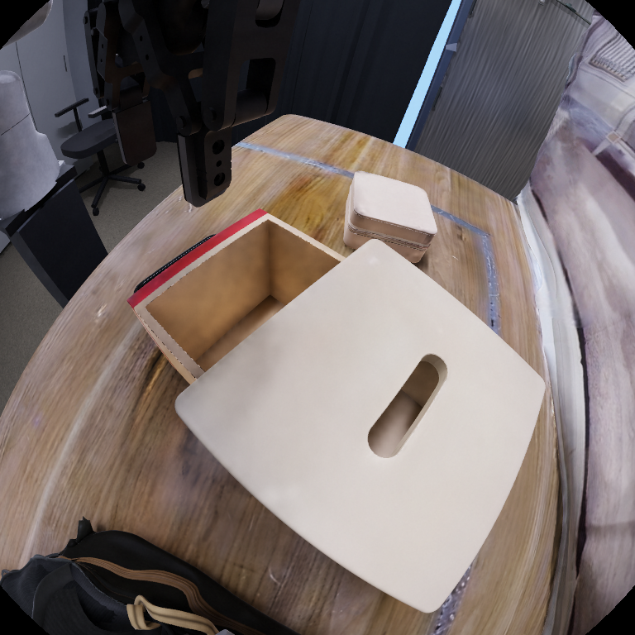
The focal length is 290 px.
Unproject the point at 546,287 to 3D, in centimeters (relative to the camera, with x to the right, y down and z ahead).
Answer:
(37.3, -4.9, 35.9)

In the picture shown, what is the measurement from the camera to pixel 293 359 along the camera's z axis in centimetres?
12.2

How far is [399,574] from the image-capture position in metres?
0.079

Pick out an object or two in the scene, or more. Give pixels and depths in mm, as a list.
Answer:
- pale wooden box (378, 394): 120 mm

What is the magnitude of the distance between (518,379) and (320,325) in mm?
120

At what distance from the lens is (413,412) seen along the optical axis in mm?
222

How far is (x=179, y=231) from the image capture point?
0.299m

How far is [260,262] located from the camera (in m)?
0.216

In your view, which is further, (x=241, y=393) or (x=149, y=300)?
(x=149, y=300)

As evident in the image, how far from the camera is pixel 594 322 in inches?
9.90

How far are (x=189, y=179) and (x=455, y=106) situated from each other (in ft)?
6.101

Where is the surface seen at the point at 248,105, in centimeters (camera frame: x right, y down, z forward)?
(-2.2, -6.8, 7.2)

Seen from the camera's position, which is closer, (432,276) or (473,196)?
(432,276)

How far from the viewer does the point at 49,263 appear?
0.353 meters

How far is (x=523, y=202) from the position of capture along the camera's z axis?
1.658 feet

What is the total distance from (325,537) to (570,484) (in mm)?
306

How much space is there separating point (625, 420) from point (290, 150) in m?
0.603

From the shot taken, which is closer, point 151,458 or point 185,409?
point 185,409
